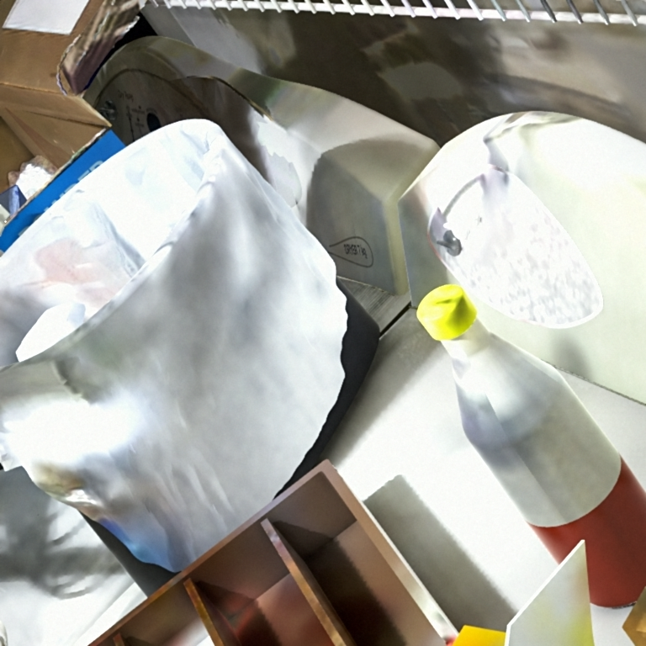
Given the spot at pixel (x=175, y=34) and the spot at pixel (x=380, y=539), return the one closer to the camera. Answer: The spot at pixel (x=380, y=539).
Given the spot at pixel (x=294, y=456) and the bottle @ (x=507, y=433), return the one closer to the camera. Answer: The bottle @ (x=507, y=433).
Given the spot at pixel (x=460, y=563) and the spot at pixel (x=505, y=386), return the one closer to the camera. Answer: The spot at pixel (x=505, y=386).
